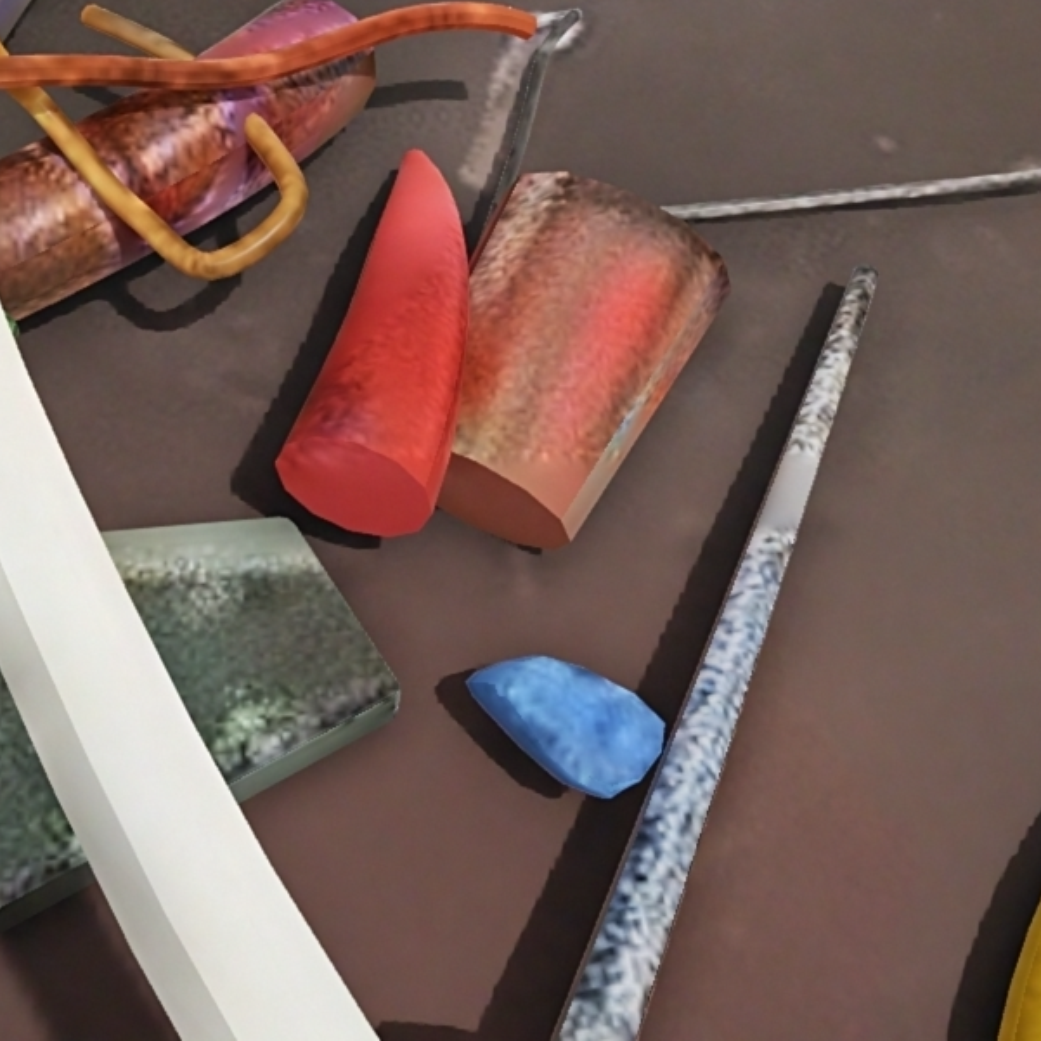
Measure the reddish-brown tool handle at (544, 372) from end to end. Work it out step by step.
Actual size ≈ 3.8 cm
Opposite edges: (462, 520), (642, 197)
Size in pixels = sqrt((642 - 462)^2 + (520 - 197)^2) = 370 px
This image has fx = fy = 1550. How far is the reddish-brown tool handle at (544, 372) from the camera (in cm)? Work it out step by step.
Distance from the camera = focal length * actual size / size in pixels = 1550 * 3.8 / 370 = 15.9 cm
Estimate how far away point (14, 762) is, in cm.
13.9
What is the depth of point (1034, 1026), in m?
0.13
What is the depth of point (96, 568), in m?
0.09
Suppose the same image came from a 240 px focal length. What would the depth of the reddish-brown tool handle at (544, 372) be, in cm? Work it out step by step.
Distance from the camera = focal length * actual size / size in pixels = 240 * 3.8 / 370 = 2.5 cm
